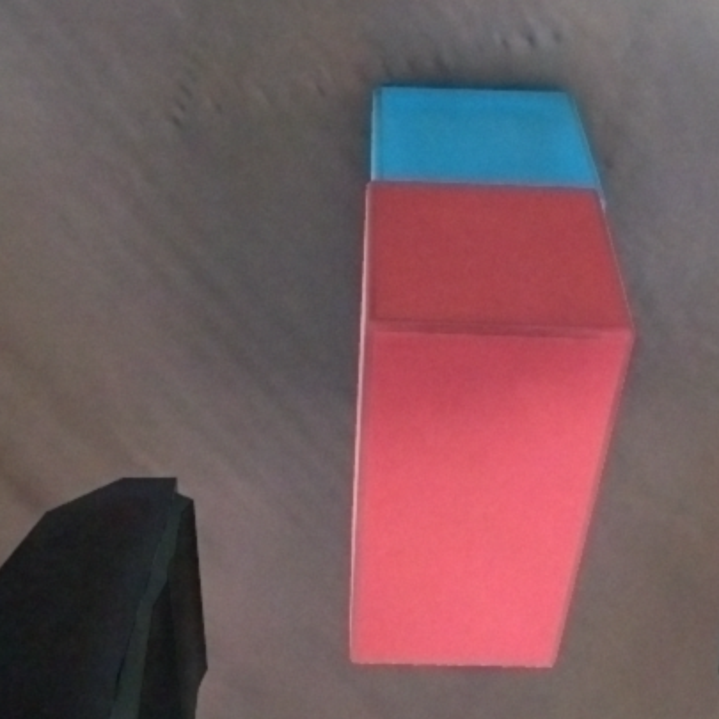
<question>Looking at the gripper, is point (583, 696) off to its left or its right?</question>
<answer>right</answer>
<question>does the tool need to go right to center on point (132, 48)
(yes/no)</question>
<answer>No</answer>
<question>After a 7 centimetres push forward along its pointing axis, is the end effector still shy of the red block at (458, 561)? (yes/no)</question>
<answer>No</answer>
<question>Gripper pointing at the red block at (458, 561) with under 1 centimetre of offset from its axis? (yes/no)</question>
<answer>No</answer>
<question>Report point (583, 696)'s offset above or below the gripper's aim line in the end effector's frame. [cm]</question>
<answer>down by 11.3</answer>
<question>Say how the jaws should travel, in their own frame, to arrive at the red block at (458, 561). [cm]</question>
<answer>right by 0.2; down by 2.1; forward by 3.3</answer>
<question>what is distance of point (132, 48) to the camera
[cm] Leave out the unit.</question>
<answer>16.6</answer>
